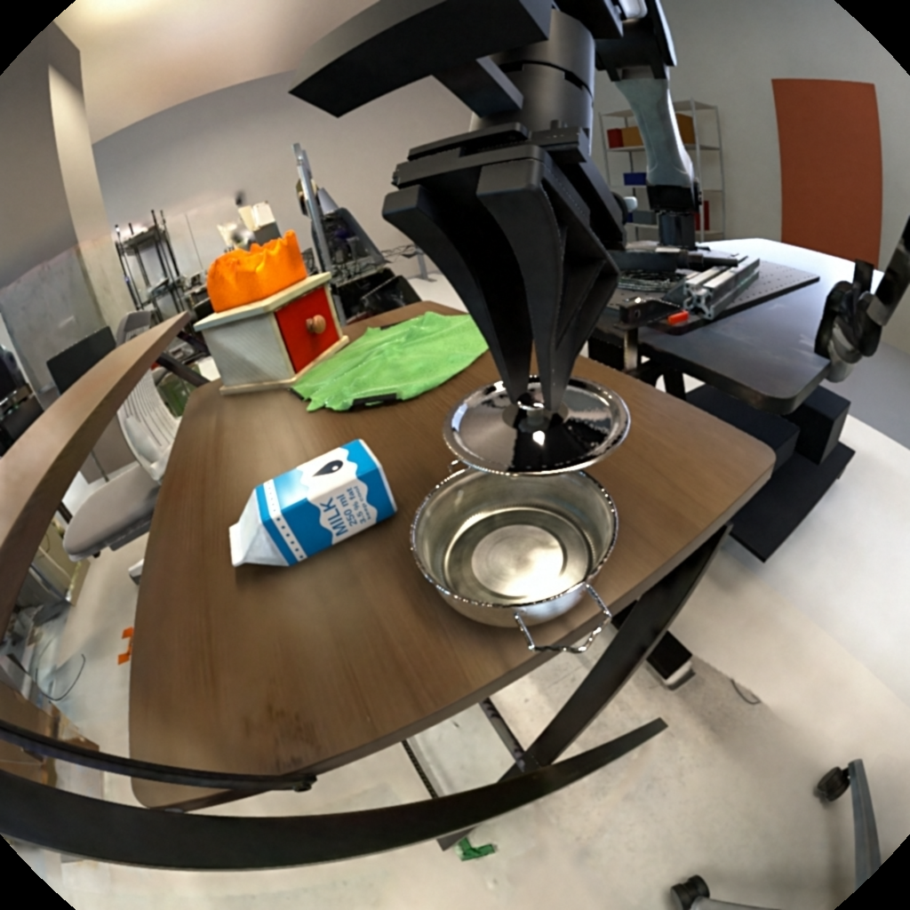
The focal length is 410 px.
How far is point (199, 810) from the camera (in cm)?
54.8
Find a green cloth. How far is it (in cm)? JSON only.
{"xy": [404, 345], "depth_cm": 50.6}
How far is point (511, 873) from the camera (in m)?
0.45
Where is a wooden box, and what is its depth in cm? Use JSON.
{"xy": [249, 352], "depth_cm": 46.2}
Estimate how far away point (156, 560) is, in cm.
25.1
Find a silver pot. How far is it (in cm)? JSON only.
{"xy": [466, 540], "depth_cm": 22.4}
